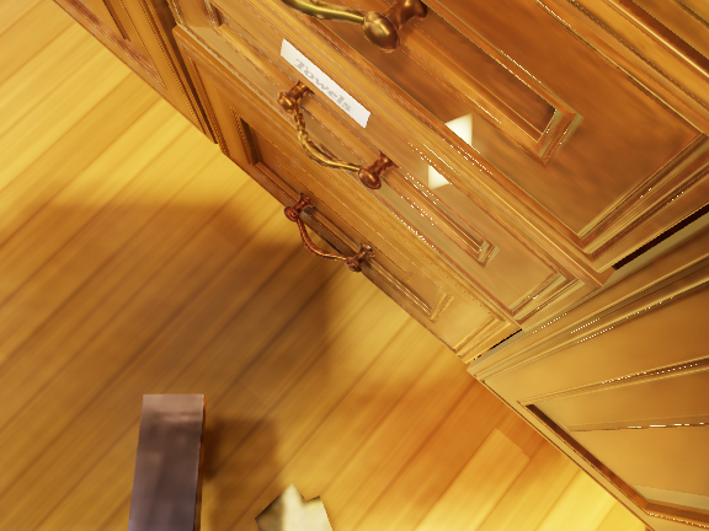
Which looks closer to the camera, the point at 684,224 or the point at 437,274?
the point at 684,224

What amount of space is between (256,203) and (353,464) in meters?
0.360

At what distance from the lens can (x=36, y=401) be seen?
2.826 ft

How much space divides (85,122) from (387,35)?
77.4 cm

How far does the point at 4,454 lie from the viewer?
84.6cm

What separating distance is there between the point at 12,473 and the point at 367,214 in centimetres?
57.4

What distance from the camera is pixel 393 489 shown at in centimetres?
83.8

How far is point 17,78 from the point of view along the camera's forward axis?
96.5 centimetres

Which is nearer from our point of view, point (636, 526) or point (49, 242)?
point (636, 526)

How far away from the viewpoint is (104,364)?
2.863 ft

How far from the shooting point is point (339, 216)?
2.129 feet

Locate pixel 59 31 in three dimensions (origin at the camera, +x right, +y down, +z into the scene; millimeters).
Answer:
(-410, -327, 983)

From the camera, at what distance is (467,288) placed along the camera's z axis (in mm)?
536

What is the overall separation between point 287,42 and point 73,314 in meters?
0.609

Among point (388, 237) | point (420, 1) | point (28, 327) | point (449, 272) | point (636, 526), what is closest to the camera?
point (420, 1)

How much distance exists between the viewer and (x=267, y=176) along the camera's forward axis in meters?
0.733

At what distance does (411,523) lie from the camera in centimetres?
82.9

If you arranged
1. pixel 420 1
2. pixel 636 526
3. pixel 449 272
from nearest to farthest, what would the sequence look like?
pixel 420 1
pixel 449 272
pixel 636 526

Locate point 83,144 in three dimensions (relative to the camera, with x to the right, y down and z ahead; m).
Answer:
(-0.362, -0.162, 0.943)

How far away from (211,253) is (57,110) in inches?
11.57

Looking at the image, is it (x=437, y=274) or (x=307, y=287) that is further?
(x=307, y=287)

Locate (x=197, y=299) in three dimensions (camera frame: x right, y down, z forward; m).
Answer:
(-0.200, 0.043, 0.893)

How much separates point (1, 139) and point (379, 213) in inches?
25.17
